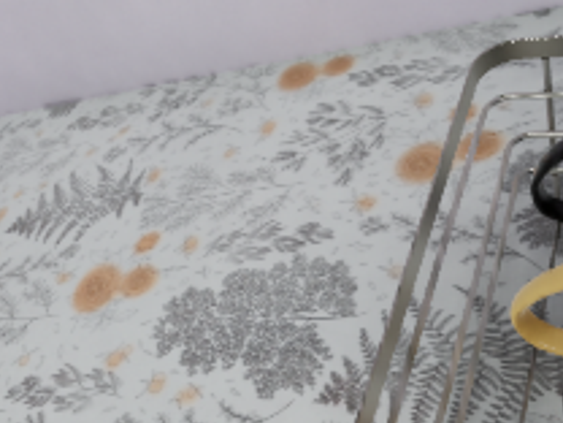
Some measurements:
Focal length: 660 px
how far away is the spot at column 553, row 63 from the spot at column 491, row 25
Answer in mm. About 76 mm
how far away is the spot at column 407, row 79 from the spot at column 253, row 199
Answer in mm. About 164 mm
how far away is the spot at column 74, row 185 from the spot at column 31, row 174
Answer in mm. About 77 mm
